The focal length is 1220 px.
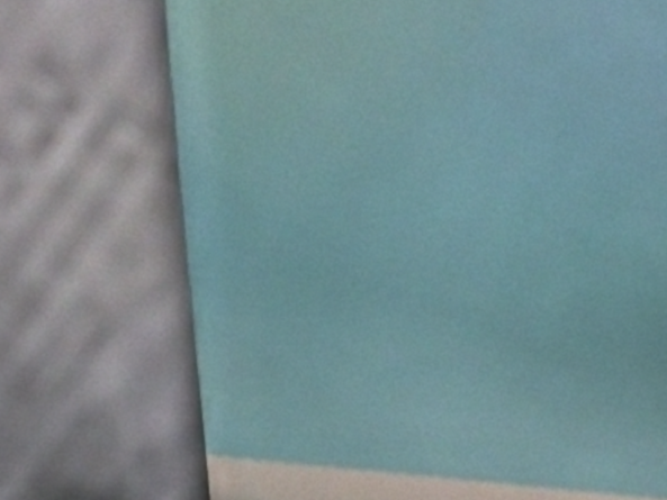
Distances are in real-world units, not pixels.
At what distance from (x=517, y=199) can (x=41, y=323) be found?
5.0 cm

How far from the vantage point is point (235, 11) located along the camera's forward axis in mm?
102

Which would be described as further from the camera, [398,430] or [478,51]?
[398,430]

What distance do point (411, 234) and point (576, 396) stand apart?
0.026 meters

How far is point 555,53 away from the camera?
0.103m

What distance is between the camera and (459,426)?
12.6 cm

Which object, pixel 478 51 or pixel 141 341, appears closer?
pixel 478 51

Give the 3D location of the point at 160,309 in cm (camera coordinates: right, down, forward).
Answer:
(-1.7, 0.6, 12.4)

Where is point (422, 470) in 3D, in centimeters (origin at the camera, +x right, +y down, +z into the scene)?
(0.9, 2.3, 12.9)

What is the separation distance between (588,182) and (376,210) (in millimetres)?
19

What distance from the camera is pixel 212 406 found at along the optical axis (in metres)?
0.126

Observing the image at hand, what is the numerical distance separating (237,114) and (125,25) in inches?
0.49

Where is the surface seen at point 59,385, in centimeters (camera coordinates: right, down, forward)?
(-2.9, 1.4, 13.0)

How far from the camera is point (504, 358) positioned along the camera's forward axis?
0.121 m

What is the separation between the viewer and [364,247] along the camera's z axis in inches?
4.50

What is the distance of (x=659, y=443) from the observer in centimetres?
12.6

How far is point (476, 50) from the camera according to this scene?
0.103 meters

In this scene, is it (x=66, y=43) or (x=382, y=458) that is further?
(x=382, y=458)

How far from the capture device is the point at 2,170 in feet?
0.380

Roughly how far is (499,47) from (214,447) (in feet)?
0.173
